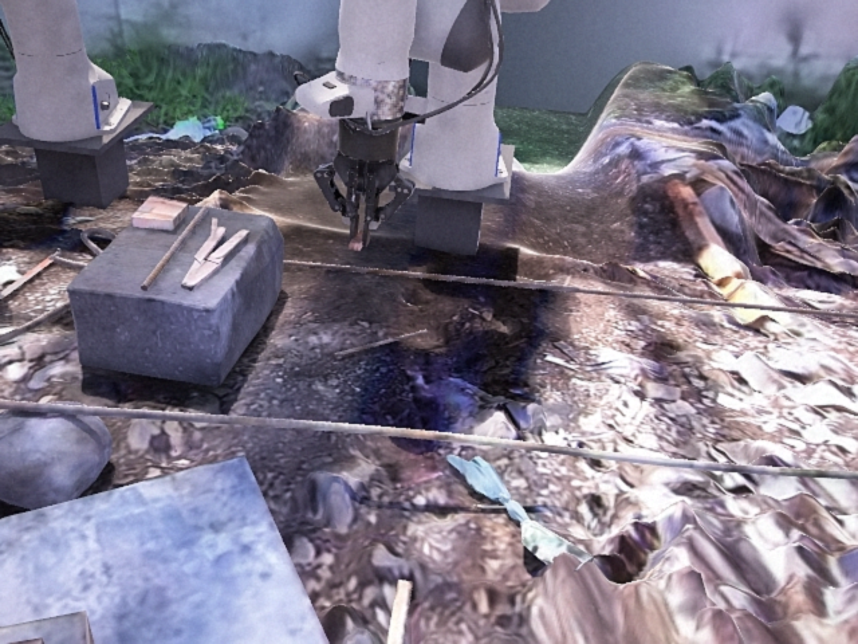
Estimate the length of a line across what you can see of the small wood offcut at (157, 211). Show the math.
Real size ≈ 6.5 cm
Opposite edges: (136, 210), (186, 214)
Apparent size = √((186 − 136)² + (214 − 210)²) = 50 px
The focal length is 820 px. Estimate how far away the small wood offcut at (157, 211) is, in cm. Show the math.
Depth = focal length × real size / apparent size = 820 × 6.5 / 50 = 106.6 cm
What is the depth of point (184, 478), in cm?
78.8
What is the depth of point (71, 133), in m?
1.402
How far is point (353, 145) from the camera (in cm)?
99.2
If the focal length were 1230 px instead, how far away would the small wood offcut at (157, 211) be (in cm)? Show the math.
Depth = focal length × real size / apparent size = 1230 × 6.5 / 50 = 159.9 cm
